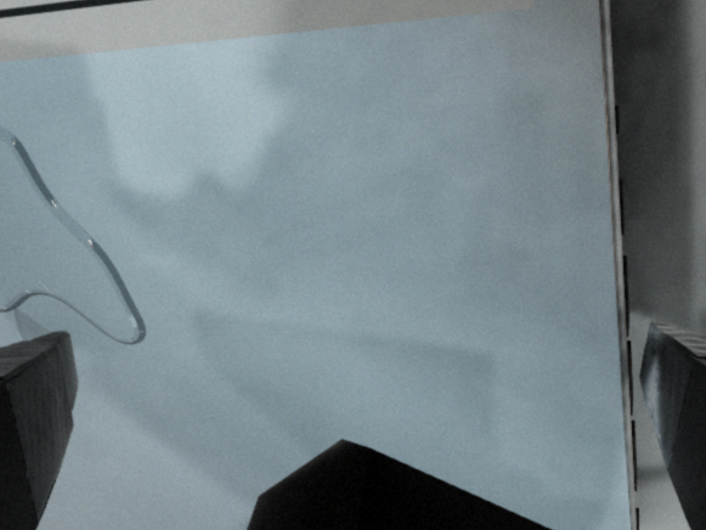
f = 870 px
distant one of point (x=673, y=478), point (x=209, y=263): Point (x=209, y=263).
distant one of point (x=683, y=241), point (x=357, y=129): Point (x=683, y=241).
range to point (x=72, y=102): 139 mm.
point (x=492, y=299) camera range: 137 mm.
point (x=696, y=111) observed depth: 134 mm.
line length point (x=683, y=241) to point (x=357, y=129): 61 mm.
